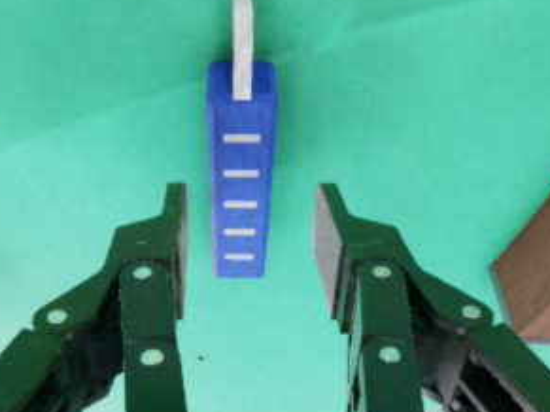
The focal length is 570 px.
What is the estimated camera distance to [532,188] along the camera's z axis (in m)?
0.23

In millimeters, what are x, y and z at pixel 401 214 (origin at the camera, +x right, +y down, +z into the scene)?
(53, 4, 235)

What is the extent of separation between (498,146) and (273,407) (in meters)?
0.26

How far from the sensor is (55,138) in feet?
0.64

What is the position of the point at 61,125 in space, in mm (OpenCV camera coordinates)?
(-75, -29, 189)

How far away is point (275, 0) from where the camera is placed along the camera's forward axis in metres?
0.16

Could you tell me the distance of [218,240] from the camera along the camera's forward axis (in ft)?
0.68

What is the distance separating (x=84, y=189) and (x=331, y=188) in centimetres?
10.7

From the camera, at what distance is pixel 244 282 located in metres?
0.27

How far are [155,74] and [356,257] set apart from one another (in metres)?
0.09

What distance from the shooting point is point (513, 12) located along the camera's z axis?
0.16 metres

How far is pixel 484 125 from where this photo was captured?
20.0cm

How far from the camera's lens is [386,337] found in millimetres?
103

